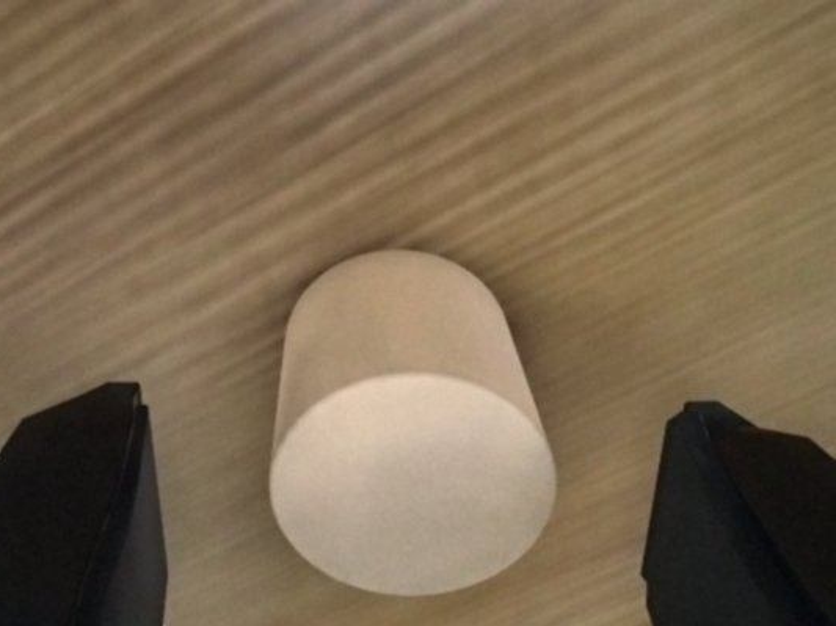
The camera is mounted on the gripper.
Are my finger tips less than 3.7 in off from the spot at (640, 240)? Yes.
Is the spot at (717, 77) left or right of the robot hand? Right.
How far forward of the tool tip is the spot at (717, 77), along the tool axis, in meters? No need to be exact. Approximately 0.03 m.
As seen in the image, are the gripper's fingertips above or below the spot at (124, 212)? Below.
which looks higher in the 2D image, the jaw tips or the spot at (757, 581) The jaw tips.
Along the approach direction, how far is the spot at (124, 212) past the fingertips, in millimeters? Approximately 30 mm.
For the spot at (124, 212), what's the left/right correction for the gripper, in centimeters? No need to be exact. Left 3 cm.
